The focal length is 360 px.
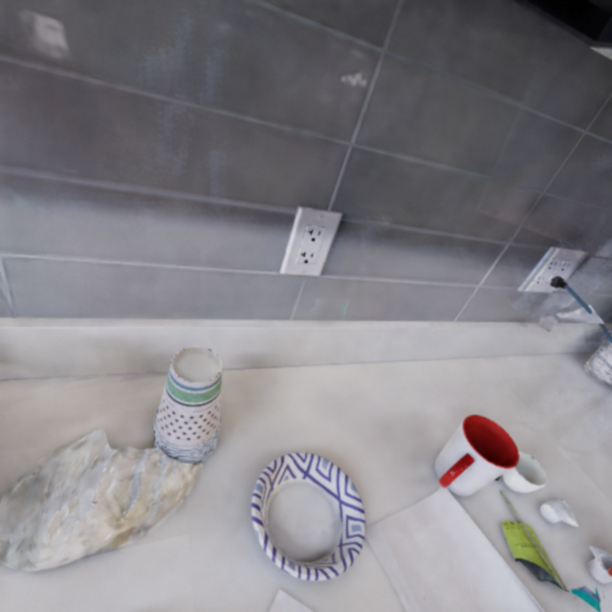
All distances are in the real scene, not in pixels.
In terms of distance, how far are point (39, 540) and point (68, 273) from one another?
0.300 m

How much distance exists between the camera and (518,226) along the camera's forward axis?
0.666 meters

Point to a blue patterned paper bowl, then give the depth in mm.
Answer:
[317, 507], 496 mm

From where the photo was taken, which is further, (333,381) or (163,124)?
(333,381)

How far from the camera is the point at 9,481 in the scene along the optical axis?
0.419m

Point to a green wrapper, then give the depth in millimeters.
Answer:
(528,555), 517 millimeters

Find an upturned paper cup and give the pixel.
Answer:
[199, 392]

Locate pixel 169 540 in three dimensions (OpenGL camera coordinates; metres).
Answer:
(-0.161, -0.277, -0.418)

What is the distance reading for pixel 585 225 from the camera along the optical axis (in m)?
0.726

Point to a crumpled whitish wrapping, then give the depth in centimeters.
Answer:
[55, 499], 38.4 centimeters

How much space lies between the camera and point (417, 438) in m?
0.645

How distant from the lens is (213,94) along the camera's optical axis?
382mm

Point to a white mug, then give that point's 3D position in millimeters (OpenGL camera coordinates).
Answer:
(487, 455), at (302, -249, -591)

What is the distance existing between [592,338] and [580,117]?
2.497 feet

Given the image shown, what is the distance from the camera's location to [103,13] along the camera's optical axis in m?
0.317

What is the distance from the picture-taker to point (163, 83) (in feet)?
1.191

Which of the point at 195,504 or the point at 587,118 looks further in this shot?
the point at 587,118

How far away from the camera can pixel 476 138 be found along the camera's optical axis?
51.6cm

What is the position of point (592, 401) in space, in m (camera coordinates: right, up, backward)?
(0.728, -0.242, -0.903)

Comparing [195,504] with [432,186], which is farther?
[432,186]

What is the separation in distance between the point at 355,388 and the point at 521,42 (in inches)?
22.90

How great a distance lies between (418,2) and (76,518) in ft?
2.169
